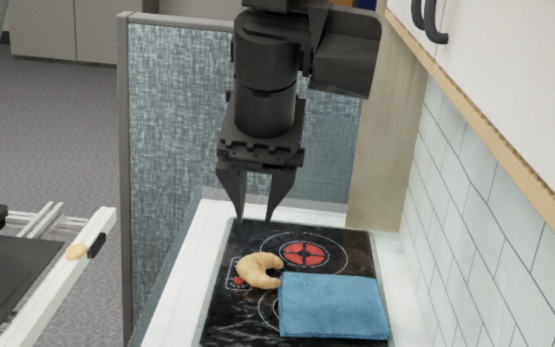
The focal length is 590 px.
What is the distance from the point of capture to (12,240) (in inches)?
27.19

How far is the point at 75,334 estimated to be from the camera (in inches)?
59.62

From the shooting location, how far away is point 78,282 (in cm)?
172.4

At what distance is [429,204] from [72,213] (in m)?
1.72

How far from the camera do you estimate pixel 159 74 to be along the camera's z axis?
33.97 inches

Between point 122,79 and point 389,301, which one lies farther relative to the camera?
point 122,79

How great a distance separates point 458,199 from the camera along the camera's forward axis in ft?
1.77

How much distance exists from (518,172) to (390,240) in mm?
548

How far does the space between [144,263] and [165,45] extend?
1.213 feet

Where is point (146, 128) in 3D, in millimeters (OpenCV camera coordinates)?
(-199, -68, 897)

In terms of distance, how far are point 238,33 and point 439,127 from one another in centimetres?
26.8

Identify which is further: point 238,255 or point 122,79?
point 122,79

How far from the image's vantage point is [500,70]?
10.81 inches

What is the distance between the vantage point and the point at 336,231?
783mm

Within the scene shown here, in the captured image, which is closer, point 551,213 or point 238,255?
point 551,213

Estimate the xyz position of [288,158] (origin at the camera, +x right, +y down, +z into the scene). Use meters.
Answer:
(0.010, -0.014, 0.534)

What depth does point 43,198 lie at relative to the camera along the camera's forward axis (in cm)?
219.3
